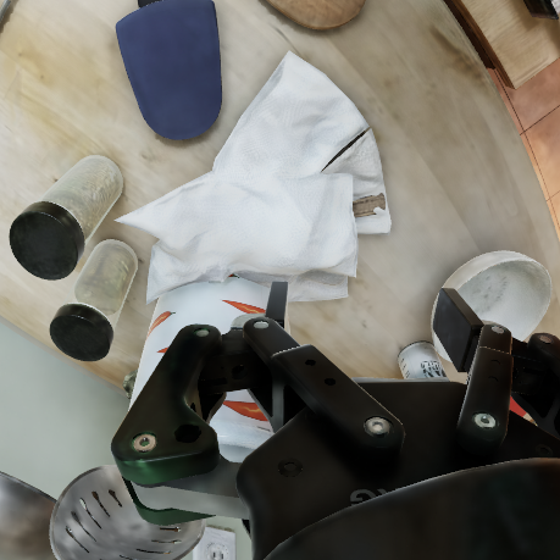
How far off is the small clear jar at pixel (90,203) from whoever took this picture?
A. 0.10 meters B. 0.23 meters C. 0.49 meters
B

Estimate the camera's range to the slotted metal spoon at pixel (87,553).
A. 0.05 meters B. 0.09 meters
B

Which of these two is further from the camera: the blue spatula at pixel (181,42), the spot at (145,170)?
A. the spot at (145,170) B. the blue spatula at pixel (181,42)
A

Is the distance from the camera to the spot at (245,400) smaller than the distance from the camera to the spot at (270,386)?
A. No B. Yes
A

